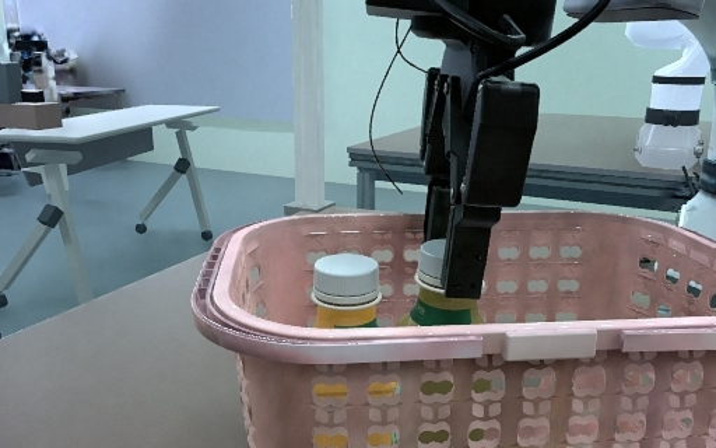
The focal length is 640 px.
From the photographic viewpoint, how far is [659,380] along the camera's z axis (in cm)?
27.8

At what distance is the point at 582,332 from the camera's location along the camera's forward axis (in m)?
0.256

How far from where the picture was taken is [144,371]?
0.575 meters

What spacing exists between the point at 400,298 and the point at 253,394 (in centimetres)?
17.6

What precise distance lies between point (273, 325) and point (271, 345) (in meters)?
0.012

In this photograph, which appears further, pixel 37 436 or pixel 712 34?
pixel 712 34

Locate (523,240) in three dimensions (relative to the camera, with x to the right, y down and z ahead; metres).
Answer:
(0.114, 0.011, 0.442)

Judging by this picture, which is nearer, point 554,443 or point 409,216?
point 554,443

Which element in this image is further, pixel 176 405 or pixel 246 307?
pixel 176 405

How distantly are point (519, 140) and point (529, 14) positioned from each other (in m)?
0.067

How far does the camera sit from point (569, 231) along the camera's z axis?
0.443m

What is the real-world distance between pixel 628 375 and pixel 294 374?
275mm

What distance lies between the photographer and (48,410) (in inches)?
20.18

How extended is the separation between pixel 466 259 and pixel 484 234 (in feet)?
0.055

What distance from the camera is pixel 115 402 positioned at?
52.5 cm

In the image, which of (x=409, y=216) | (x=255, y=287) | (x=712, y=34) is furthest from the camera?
(x=712, y=34)

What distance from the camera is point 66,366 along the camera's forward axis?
1.917ft

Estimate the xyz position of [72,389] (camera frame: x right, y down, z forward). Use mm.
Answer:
(-243, 141, 544)

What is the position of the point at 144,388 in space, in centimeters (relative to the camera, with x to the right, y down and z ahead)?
(-18.2, 14.1, 54.7)

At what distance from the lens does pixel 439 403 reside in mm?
271

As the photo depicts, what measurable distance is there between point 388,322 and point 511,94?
42.6 centimetres

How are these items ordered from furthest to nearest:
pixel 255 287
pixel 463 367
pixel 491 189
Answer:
pixel 255 287
pixel 491 189
pixel 463 367

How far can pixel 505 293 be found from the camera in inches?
17.65
